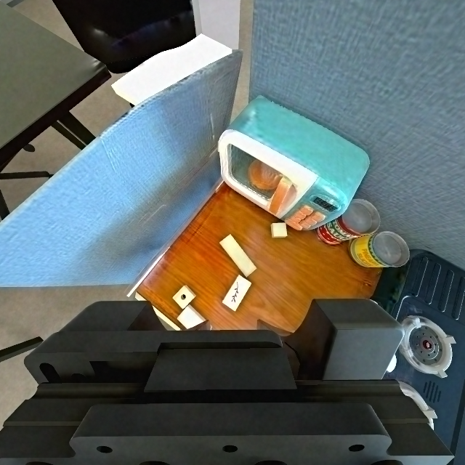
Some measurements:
**How far must the jaws travel forward to reach the level of the block at pixel column 240, row 288? Measure in inches. No need to be exact. Write numbers in words.**
five inches

**For alignment with the long wooden block at pixel column 241, row 257, is a rightward move of the end effector required? Write 1 for yes and 0 for no.**
1

**how far ahead along the gripper direction is the long wooden block at pixel column 241, row 257
Measure in inches. No need to be exact. Write numbers in words.**
seven inches

